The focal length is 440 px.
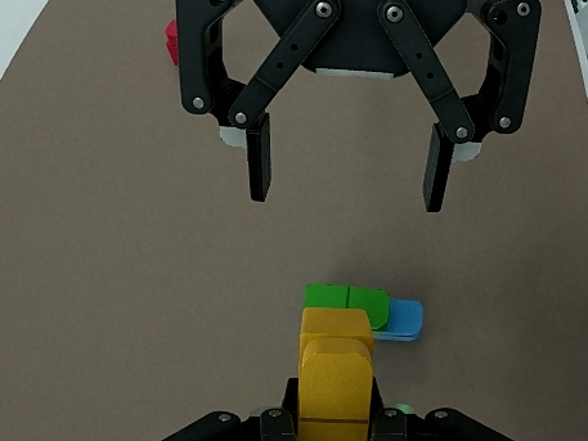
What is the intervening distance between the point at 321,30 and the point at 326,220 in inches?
10.84

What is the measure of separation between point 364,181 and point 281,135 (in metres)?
0.10

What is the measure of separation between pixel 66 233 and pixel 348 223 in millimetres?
296

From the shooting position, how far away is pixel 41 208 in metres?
0.44

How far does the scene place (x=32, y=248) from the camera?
0.42 m

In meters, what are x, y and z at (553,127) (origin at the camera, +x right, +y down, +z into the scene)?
(0.294, -0.100, 0.425)

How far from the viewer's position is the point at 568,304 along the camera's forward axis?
364 mm

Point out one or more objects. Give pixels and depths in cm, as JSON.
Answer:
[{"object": "yellow block", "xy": [346, 347], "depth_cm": 15.9}]

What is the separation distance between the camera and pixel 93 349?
0.39 metres

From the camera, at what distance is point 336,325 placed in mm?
180

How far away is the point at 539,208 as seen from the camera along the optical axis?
1.304 ft

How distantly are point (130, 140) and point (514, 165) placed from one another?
1.366 feet

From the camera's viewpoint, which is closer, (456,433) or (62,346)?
(456,433)

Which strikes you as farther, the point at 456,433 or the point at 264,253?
the point at 264,253

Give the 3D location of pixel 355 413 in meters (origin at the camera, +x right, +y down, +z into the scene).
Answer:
(0.022, 0.074, 0.154)

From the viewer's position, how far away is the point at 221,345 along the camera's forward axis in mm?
381

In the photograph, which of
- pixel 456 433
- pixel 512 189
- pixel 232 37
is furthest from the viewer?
pixel 232 37

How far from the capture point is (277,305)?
1.279 feet
